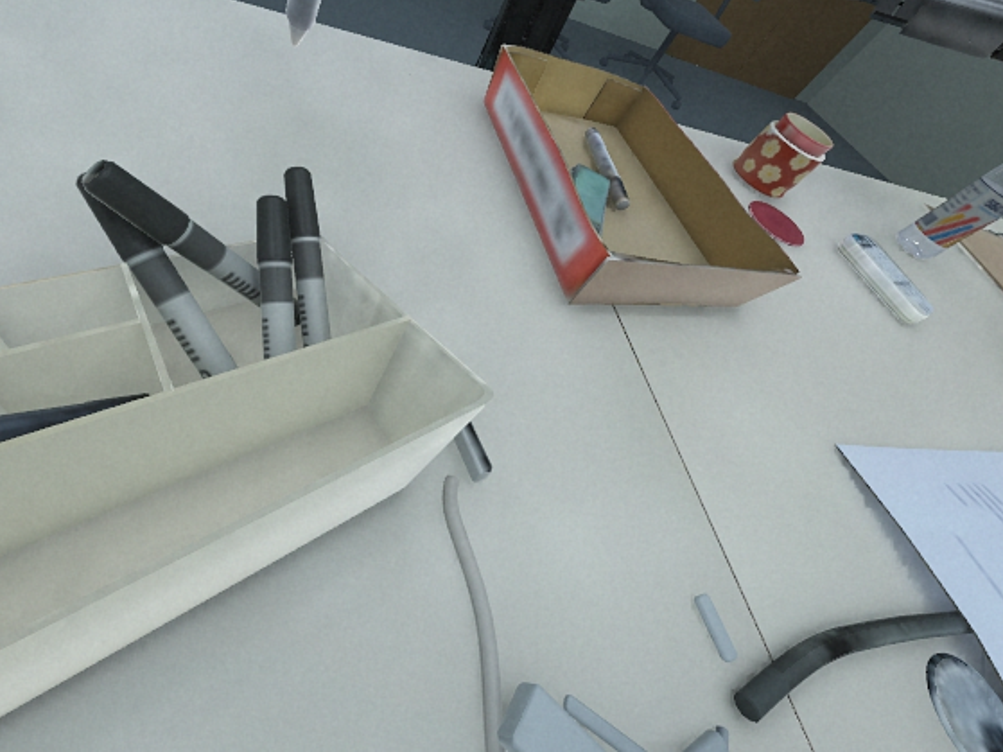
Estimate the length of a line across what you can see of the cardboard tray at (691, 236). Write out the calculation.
Real size ~ 35.3 cm
Edges: (496, 61), (699, 304)
Size in pixels = sqrt((699 - 496)**2 + (304 - 61)**2) = 317 px
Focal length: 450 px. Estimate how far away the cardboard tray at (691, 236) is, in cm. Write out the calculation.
Distance = focal length * real size / size in pixels = 450 * 35.3 / 317 = 50.1 cm
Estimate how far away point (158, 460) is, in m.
0.199
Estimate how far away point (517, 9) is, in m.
1.000
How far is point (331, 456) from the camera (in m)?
0.263
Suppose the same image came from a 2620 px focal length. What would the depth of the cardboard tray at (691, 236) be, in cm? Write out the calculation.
Distance = focal length * real size / size in pixels = 2620 * 35.3 / 317 = 291.8 cm
